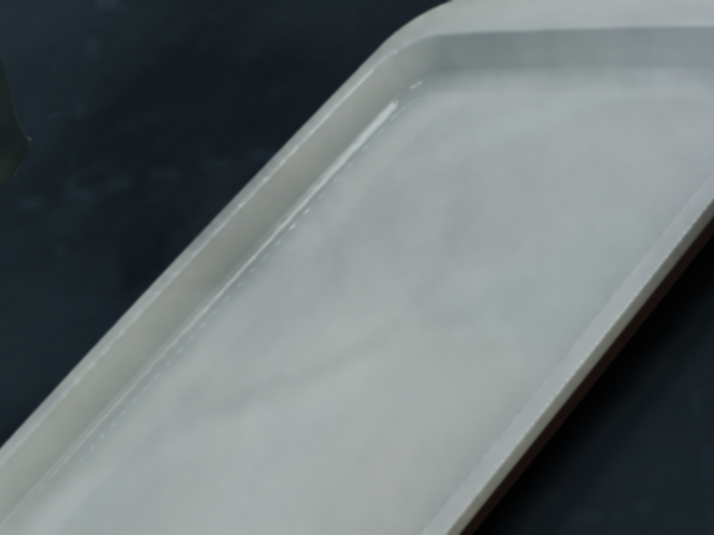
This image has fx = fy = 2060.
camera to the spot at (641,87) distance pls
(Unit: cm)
It's roughly 42.6cm from the lens.
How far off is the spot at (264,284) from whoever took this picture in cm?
Its depth is about 45.8cm.
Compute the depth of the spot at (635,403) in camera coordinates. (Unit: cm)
The depth is 35.0cm.
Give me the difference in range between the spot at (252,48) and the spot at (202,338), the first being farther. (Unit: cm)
By about 12.3cm.
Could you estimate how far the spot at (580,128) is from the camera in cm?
The spot at (580,128) sits about 42.8cm away.
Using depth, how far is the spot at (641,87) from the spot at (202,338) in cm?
Looks like 11.1cm.
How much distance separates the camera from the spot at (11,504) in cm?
The spot at (11,504) sits about 44.1cm away.
